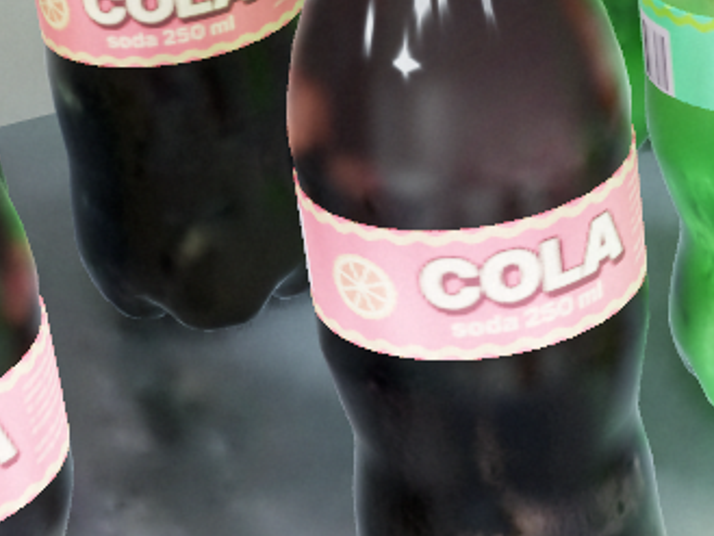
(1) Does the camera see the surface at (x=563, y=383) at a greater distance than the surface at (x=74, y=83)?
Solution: No
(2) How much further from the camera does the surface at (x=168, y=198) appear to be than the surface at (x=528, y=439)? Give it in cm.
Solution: Close to 12.3 centimetres.
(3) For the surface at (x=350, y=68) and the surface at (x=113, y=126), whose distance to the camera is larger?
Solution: the surface at (x=113, y=126)
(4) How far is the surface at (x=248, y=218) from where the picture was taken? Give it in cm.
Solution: The surface at (x=248, y=218) sits about 63.6 centimetres away.
